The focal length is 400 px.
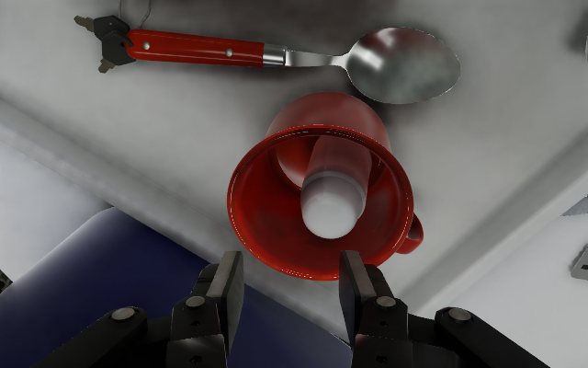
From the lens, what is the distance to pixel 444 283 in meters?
0.29

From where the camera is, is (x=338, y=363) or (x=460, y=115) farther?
(x=338, y=363)

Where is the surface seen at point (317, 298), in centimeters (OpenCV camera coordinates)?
(1.8, 8.9, 31.6)

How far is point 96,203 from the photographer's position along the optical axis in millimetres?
322

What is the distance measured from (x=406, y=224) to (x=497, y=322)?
199 mm

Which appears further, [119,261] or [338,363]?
[338,363]

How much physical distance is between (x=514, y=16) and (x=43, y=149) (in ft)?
0.97

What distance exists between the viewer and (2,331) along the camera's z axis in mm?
194

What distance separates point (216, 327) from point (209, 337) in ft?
0.04

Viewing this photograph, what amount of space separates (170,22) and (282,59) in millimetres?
72

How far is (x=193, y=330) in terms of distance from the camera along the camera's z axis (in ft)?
0.33

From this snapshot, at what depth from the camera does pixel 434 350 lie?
0.345 feet

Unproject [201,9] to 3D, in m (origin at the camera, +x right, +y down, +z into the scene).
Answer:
(-0.054, -0.101, 0.235)

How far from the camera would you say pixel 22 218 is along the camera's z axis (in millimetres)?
339

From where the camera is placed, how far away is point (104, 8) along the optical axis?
0.791 feet

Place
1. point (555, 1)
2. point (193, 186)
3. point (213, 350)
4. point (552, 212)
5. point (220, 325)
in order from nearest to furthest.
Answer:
point (213, 350) → point (220, 325) → point (555, 1) → point (552, 212) → point (193, 186)

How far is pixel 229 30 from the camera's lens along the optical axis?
0.783 feet
